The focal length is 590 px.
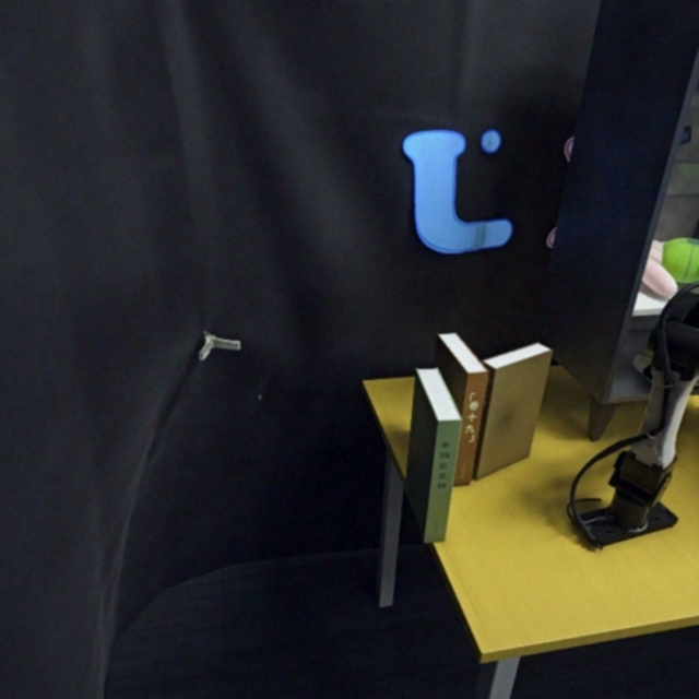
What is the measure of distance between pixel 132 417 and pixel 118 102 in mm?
535

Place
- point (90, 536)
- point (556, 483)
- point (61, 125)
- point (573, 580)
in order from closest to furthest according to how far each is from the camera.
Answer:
point (61, 125)
point (90, 536)
point (573, 580)
point (556, 483)

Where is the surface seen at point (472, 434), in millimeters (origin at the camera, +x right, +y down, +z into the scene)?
(239, 164, 1153)

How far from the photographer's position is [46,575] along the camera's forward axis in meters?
0.718

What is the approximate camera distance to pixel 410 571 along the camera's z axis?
195.9cm

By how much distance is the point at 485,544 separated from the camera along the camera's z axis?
1.073 meters

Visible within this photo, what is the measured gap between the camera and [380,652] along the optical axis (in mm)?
1697

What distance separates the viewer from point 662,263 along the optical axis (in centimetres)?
131.6

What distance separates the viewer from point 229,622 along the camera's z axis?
176.9 centimetres

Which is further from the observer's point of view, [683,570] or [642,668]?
[642,668]

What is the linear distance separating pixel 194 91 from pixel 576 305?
92.6 cm

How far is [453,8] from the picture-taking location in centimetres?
124.5

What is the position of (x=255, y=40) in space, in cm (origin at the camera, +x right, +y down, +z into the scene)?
(-18.1, -59.1, 113.7)

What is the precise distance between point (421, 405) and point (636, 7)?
84.0cm

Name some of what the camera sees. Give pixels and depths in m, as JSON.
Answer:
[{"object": "green book", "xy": [435, 400], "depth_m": 0.998}]

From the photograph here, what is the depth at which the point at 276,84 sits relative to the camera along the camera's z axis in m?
1.184

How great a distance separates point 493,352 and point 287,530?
2.876ft

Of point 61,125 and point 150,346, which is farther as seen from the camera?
point 150,346
